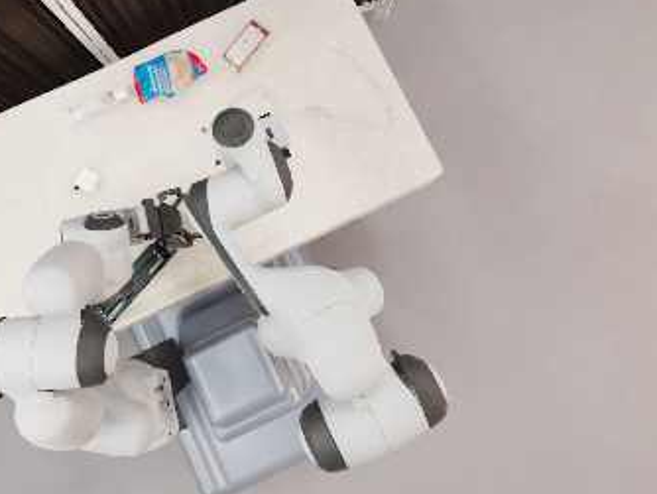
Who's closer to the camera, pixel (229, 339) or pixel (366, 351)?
Pixel (366, 351) is nearer.
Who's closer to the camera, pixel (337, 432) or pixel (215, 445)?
Pixel (337, 432) is nearer.
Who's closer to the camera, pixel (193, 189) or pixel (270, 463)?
Pixel (193, 189) is nearer.
